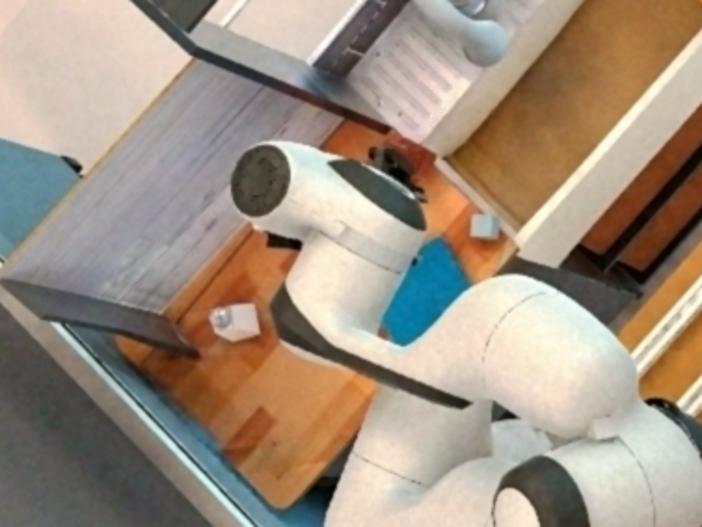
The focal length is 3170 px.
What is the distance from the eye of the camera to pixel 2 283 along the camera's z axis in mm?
3136

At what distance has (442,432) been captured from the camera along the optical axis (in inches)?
114.87

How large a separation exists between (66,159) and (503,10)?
2.977ft

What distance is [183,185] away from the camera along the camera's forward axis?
10.789 feet

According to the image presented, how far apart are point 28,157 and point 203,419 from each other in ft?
2.13

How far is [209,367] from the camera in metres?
3.48

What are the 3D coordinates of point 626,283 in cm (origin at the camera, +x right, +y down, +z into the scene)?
(33.1, 2.5, 381.7)

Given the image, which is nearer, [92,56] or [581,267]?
[581,267]

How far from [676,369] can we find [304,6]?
1.00 metres

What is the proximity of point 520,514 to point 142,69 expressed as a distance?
5.373 feet

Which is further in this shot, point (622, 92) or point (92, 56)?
point (92, 56)

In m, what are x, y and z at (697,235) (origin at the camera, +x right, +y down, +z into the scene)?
(0.420, -0.034, 3.848)

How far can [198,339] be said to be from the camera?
3491 mm

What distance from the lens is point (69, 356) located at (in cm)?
413.5

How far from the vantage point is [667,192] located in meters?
3.68

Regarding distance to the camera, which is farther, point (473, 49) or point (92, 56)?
point (92, 56)

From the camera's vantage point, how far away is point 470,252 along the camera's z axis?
3388mm
